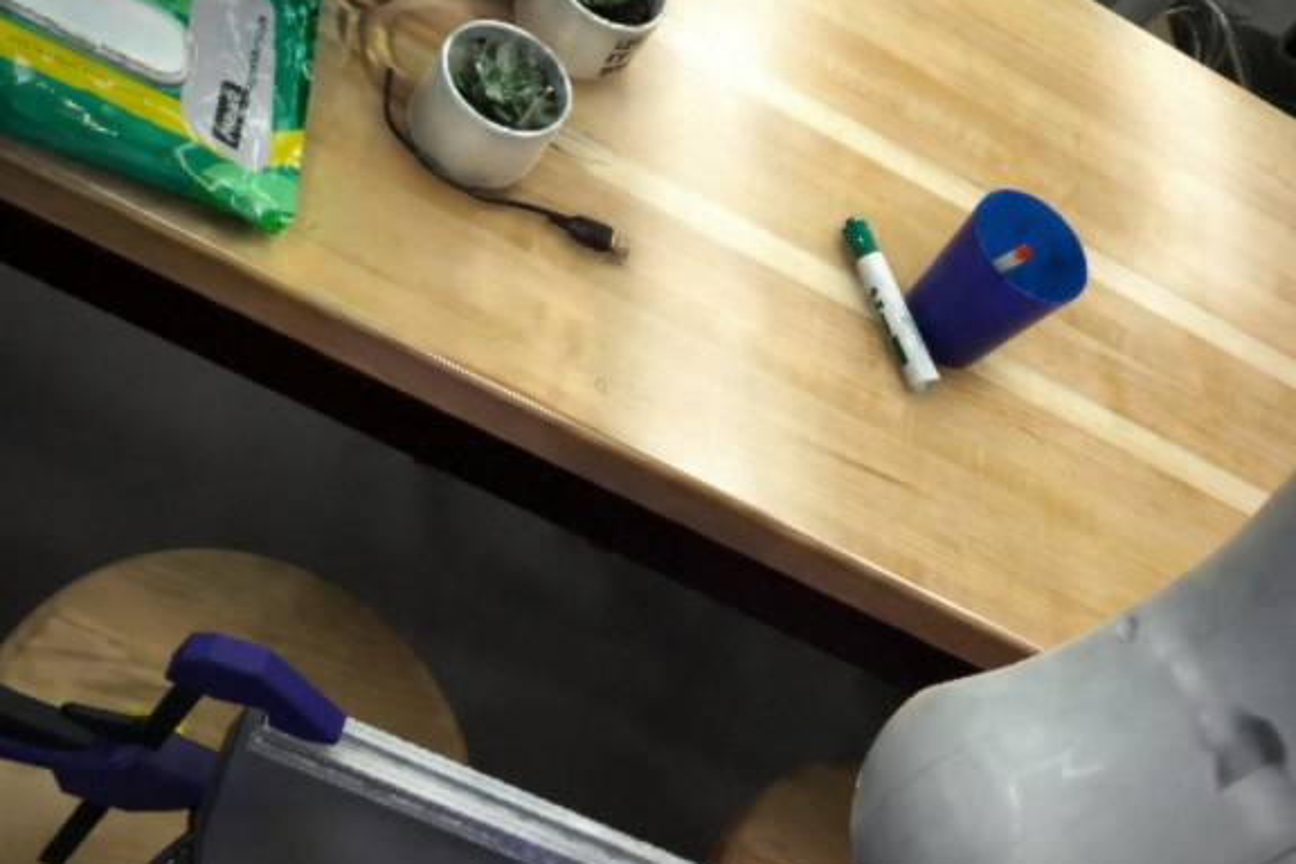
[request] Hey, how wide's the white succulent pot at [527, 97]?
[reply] 79 millimetres
